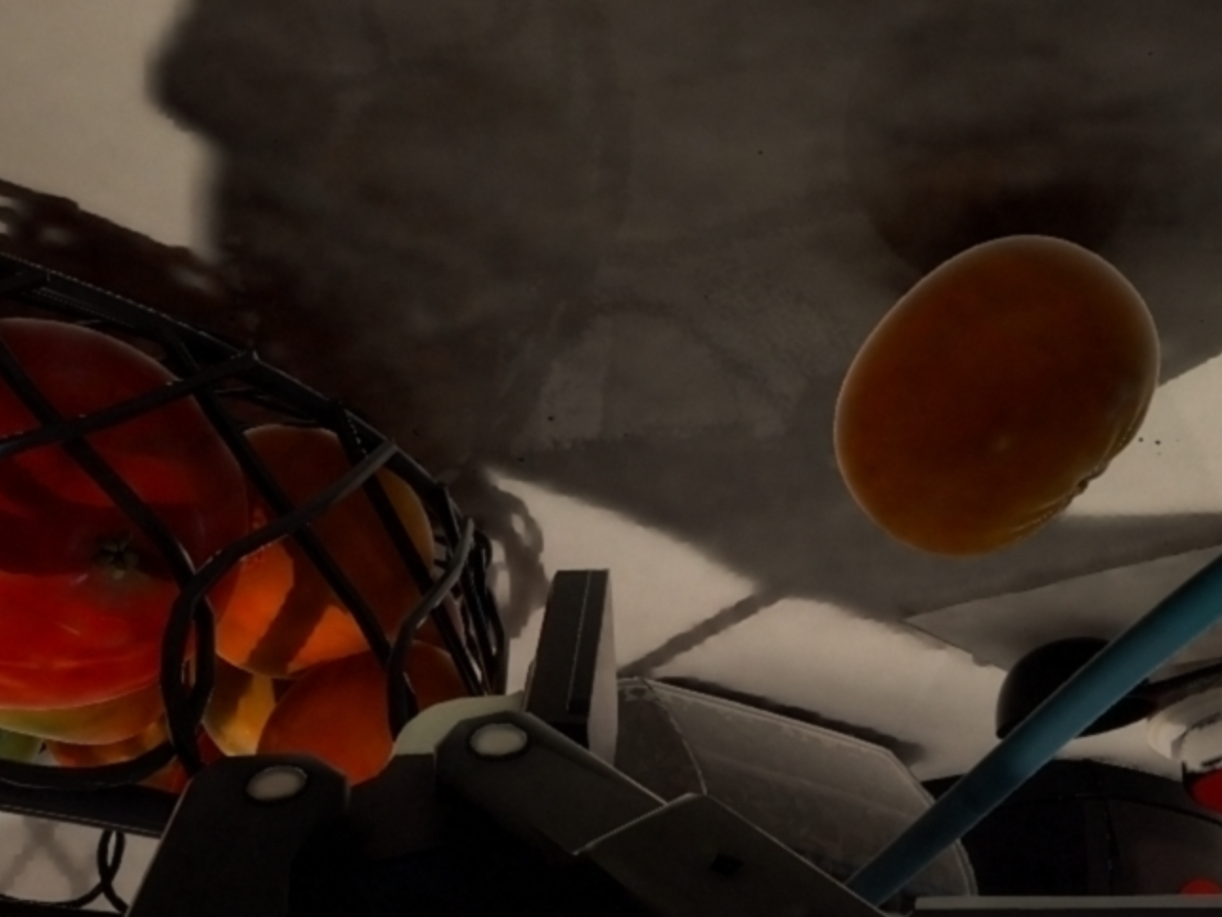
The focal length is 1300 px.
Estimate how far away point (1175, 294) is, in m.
0.224
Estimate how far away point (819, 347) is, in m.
0.249
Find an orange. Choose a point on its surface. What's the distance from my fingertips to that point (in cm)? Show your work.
Where the fingertips would meet: at (935, 595), depth ~ 16.9 cm
Orange: at (1022, 360), depth ~ 18.4 cm
Ahead = object depth - fingertip depth = 18.4 - 16.9 = 1.5 cm
Right of the fingertips ~ 1.6 cm
Down from the fingertips ~ -3.3 cm
Straight-line distance = sqrt(ahead**2 + right**2 + down**2) = sqrt(1.5**2 + 1.6**2 + (-3.3)**2) = 4.0 cm
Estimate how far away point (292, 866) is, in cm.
9.9
